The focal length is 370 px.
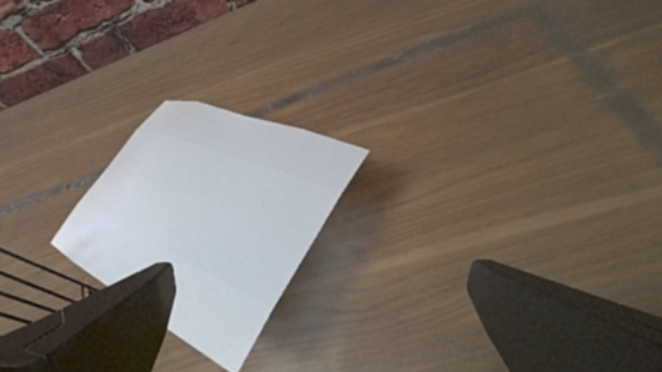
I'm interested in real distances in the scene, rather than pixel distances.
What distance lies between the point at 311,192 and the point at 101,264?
0.21 meters

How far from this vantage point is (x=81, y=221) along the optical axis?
353 millimetres

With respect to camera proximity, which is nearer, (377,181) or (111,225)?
(111,225)

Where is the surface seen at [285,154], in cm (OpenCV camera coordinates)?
(-4.9, -2.5, 34.4)

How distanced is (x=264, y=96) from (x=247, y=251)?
28.9 centimetres

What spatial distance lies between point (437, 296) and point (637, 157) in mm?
212

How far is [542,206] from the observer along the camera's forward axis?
361mm

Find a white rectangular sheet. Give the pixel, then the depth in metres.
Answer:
(195,215), 0.319 metres

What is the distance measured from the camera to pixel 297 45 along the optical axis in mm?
568

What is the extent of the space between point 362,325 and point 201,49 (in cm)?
51.7

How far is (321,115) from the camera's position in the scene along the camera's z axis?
1.572 ft

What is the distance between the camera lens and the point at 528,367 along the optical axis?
0.286 ft

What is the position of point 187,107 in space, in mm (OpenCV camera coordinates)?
(-169, -83, 414)

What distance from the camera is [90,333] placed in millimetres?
58

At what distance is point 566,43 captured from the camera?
1.533 feet

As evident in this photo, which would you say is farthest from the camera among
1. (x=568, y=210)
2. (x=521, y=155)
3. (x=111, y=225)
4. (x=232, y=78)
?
(x=232, y=78)

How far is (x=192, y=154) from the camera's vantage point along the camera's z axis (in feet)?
1.20
